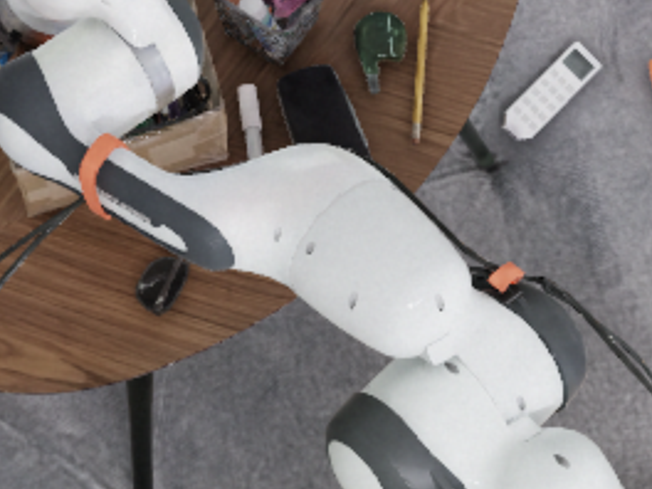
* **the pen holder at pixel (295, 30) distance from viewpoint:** 2.10 meters
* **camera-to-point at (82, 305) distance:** 2.09 meters
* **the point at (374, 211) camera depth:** 1.64 meters
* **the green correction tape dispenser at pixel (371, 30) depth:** 2.17 meters
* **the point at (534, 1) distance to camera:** 2.70 meters
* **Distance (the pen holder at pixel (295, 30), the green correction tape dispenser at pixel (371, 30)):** 0.10 meters
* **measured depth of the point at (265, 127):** 2.15 meters
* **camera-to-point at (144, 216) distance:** 1.71 meters
